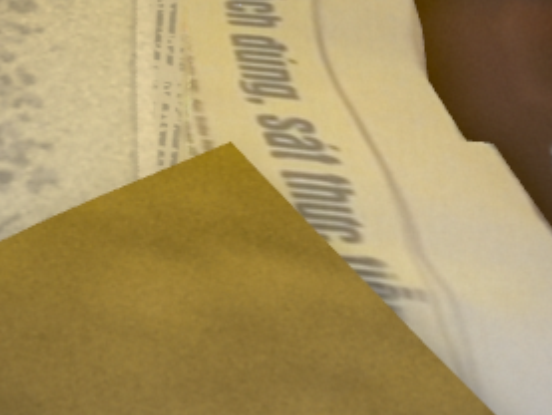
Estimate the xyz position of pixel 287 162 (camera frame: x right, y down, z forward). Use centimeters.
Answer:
(0.3, -1.2, 32.6)

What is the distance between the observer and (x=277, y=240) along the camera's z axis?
30.5 cm

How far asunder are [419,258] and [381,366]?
1.54 inches

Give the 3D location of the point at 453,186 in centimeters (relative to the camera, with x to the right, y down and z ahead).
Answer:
(4.8, -0.6, 33.2)

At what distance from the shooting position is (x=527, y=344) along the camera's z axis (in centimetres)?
29.8

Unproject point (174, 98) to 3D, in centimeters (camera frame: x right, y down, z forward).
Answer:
(-2.8, -2.9, 33.5)

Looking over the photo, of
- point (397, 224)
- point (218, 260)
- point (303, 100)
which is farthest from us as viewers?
point (303, 100)

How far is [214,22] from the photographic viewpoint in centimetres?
35.7

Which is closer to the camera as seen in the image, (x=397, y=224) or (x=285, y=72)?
(x=397, y=224)

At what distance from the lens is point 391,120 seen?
1.130 ft

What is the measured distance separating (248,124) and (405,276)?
61mm

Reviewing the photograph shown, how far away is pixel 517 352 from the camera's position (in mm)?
296

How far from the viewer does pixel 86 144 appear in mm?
320

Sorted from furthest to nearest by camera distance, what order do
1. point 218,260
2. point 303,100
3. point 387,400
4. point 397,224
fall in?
point 303,100 → point 397,224 → point 218,260 → point 387,400

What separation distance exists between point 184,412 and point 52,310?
4.0 cm

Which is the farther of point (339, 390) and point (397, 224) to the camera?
point (397, 224)

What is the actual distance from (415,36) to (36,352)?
157 mm

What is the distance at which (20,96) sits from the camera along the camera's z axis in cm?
32.9

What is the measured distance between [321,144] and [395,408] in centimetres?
8.5

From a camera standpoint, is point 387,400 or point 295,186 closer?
point 387,400

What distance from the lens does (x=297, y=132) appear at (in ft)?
1.096

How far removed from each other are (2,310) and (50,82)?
78mm

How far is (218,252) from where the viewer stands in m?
0.300
